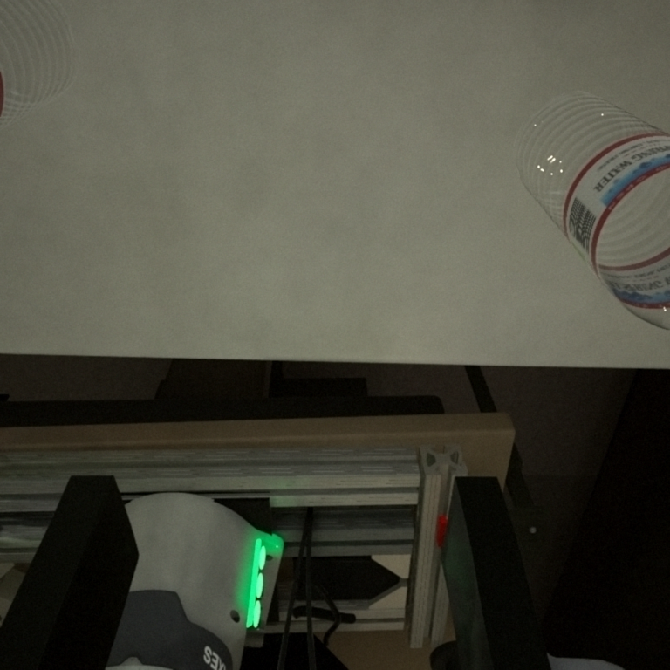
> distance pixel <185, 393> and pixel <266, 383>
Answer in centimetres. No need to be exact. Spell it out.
nine centimetres
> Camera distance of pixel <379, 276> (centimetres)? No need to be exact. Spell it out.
forty centimetres
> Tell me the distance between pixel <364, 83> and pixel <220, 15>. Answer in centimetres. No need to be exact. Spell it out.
eight centimetres
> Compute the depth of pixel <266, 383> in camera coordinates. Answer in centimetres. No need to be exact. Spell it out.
sixty-seven centimetres
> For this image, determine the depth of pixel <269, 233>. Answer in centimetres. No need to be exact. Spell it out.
thirty-eight centimetres
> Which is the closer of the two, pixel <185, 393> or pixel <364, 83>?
pixel <364, 83>
